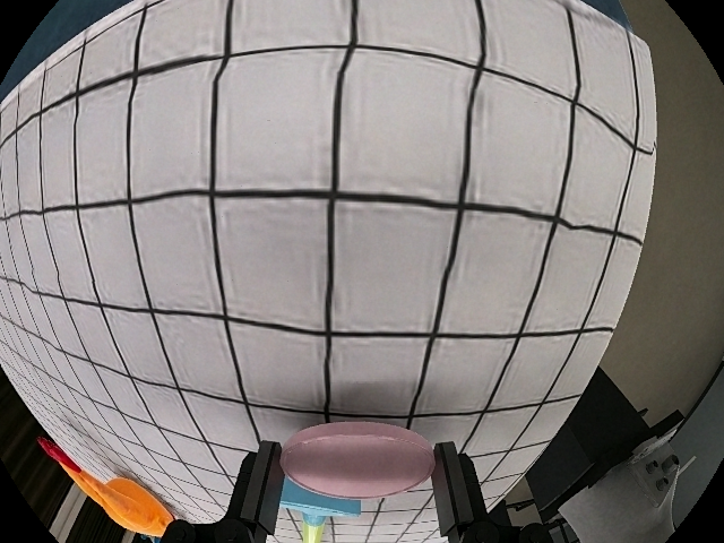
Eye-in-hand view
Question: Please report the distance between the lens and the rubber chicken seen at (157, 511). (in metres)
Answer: That's 0.188m.

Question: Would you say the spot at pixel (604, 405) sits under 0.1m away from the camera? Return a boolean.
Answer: False

